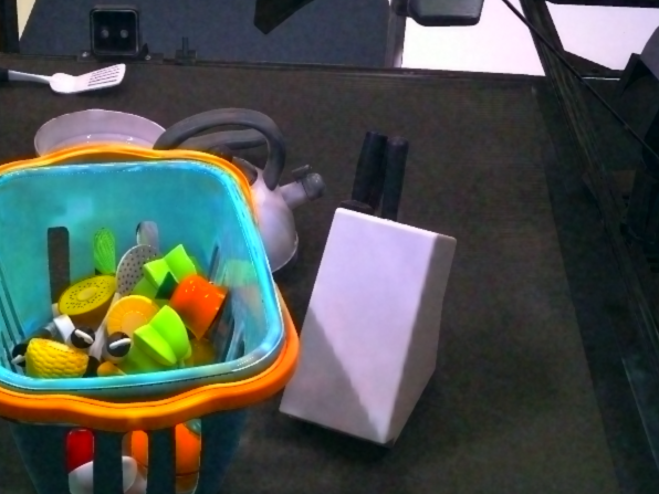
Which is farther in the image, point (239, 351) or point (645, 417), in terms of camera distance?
point (645, 417)

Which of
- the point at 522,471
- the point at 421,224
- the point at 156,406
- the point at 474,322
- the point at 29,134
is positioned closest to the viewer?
the point at 156,406

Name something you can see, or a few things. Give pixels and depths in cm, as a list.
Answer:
- white box (363, 351): 91.6 cm
- white toy kettle (295, 195): 109.3 cm
- orange toy food (211, 297): 92.0 cm
- kitchen knife (398, 145): 91.9 cm

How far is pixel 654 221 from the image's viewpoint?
1.123m

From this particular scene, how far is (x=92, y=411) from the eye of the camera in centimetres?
75.7

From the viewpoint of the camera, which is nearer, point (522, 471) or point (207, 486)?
point (207, 486)

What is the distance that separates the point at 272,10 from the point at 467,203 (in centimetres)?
33.2

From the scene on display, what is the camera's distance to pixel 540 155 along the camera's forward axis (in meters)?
1.281

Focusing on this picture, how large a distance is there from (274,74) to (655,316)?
0.486 metres

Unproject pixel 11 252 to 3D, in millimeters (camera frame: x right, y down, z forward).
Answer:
(-215, 4, 964)

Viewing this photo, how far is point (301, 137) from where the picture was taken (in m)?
1.282

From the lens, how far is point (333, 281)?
0.924 metres

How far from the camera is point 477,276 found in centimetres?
111.4

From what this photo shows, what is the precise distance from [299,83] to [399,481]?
1.817 feet

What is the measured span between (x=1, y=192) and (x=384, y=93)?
1.673ft

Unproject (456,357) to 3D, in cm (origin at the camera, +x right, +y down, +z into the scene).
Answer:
(9.1, 7.9, 102.7)

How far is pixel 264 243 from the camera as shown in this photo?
106.6cm

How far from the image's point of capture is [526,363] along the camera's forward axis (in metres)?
1.026
